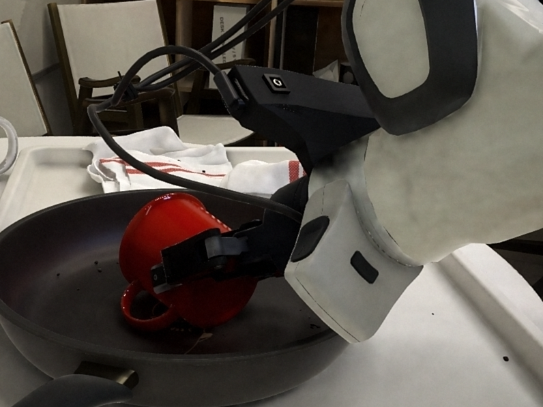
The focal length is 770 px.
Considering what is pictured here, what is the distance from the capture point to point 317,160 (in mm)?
502

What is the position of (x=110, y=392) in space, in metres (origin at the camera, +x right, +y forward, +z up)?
(-0.092, 0.438, -0.108)

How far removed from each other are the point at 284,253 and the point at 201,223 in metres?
0.118

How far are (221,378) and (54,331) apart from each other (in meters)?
0.172

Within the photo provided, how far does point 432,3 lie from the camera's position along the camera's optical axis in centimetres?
39.8

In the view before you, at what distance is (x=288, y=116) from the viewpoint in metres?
0.484

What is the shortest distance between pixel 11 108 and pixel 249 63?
85.0 cm

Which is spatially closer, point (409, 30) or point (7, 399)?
point (409, 30)

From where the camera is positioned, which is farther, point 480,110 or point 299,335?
point 299,335

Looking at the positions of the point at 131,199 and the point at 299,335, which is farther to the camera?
the point at 131,199

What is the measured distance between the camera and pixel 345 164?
463mm

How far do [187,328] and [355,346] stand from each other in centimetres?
13.2

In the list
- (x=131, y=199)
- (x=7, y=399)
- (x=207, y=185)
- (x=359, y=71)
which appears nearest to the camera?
(x=359, y=71)

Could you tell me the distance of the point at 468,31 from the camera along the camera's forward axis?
15.64 inches

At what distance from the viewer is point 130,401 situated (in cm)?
50.0

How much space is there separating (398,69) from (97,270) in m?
0.383

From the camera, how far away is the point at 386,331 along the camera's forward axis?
0.636 meters

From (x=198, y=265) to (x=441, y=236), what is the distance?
0.165 metres

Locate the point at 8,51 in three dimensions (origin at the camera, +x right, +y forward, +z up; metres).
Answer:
(-0.671, 1.951, 0.388)

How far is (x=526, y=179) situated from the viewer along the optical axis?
1.268 feet

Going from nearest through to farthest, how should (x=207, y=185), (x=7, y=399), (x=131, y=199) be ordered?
(x=207, y=185) < (x=7, y=399) < (x=131, y=199)

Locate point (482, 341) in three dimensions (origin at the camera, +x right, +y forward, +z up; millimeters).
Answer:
(170, 632, -111)

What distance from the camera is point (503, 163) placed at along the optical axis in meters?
0.389
